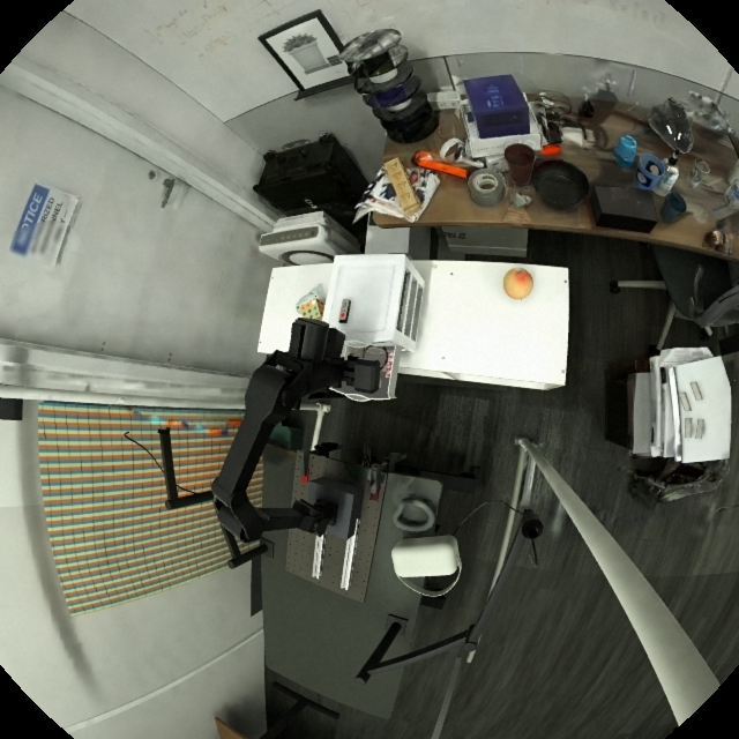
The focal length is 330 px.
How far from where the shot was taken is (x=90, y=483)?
0.86 m

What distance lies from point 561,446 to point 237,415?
5.319 ft

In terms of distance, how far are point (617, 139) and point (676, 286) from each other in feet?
1.97

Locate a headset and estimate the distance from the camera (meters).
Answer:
(428, 558), 0.713 meters

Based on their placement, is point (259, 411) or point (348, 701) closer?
point (259, 411)

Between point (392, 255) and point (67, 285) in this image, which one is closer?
point (392, 255)

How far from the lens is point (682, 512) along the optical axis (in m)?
1.01

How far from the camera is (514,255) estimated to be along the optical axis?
4.978 feet

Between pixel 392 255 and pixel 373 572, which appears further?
pixel 373 572

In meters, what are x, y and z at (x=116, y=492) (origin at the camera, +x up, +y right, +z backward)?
(-0.489, -1.007, -0.955)

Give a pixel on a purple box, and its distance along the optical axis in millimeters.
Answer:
[493, 117], 638 millimeters

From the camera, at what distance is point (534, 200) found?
79.7cm

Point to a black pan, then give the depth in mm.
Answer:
(567, 178), 748 mm

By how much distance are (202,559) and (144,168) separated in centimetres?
189.7

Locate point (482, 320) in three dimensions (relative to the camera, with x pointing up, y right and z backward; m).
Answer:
(0.121, 0.277, -0.763)

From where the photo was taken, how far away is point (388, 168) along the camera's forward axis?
3.116 ft

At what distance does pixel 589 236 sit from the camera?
1367 mm

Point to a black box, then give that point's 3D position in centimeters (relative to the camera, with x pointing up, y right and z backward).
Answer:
[610, 215], at (41.6, 65.0, -64.2)

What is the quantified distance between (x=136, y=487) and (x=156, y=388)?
17.10 inches

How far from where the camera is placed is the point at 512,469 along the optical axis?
1.44 meters

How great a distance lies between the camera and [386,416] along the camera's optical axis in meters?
1.73
